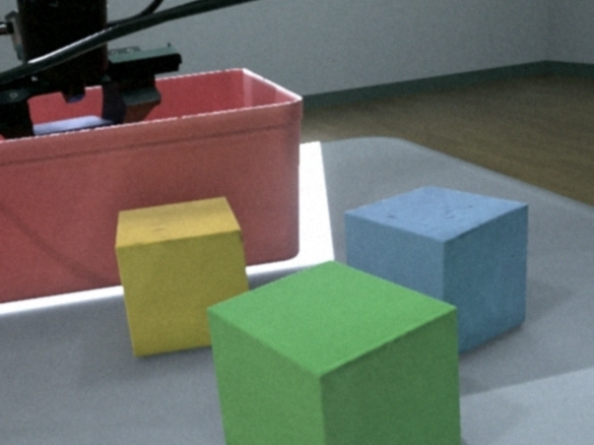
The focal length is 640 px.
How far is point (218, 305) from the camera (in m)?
0.228
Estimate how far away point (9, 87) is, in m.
0.438
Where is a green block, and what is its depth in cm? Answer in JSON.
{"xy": [315, 368], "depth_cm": 18.2}
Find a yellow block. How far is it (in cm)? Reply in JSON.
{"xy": [187, 264], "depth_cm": 30.6}
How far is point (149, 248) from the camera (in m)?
0.302
